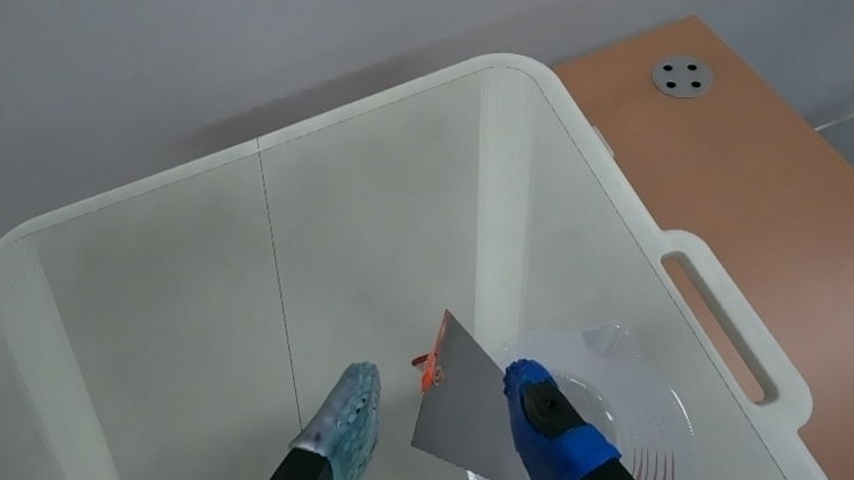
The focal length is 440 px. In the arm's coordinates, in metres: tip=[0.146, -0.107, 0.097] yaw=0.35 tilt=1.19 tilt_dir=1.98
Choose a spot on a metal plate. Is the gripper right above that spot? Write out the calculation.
Metal plate: at (453, 410)
Spot straight below the gripper: (460, 370)
Gap right in the image ≈ -0.003 m
Gap up in the image ≈ -0.014 m
Image right, in the arm's axes = (cos(yaw), sin(yaw)) = (cos(0.35), sin(0.35)) = (0.939, 0.343)
Image up, in the arm's axes = (-sin(yaw), cos(yaw)) = (-0.343, 0.939)
Move = gap right * image right + gap up * image up = -0.003 * (0.939, 0.343) + (-0.014) * (-0.343, 0.939) = (0.002, -0.014) m
Goal = tip + move = (0.146, -0.107) + (0.002, -0.014) = (0.148, -0.121) m
Distance to move = sqrt(0.002^2 + (-0.014)^2) = 0.014 m
Lined up (within 0.02 m)? 0.014 < 0.02, so yes
